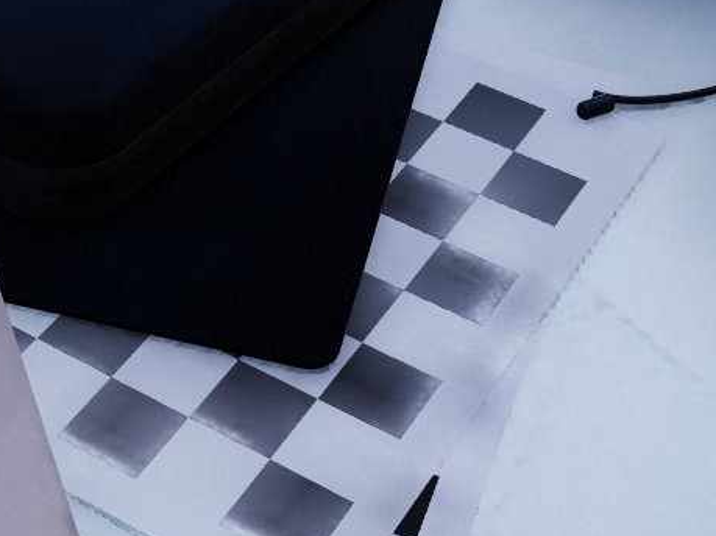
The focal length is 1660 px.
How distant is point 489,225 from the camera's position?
2.194 feet

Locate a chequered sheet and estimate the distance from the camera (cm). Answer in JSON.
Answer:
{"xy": [478, 262], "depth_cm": 65.2}

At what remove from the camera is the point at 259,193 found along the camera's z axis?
662 millimetres

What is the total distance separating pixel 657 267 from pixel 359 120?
136 mm

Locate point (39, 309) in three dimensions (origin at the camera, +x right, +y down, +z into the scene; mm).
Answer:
(-117, 15, 608)

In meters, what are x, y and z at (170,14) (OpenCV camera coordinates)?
(-0.072, -0.098, 0.637)

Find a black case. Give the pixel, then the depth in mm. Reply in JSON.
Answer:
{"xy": [102, 33], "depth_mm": 626}

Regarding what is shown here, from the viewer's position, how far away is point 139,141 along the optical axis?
2.072 ft

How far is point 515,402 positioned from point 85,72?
0.198 m

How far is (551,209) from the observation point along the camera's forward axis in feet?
2.228

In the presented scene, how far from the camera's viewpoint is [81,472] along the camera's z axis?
0.558 metres

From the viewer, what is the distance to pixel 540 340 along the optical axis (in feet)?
2.071

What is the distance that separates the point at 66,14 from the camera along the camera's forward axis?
0.632 metres

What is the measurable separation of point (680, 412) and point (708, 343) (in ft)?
0.127

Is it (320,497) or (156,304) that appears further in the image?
(156,304)

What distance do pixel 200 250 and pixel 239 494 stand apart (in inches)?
4.52

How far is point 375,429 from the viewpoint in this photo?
587 mm
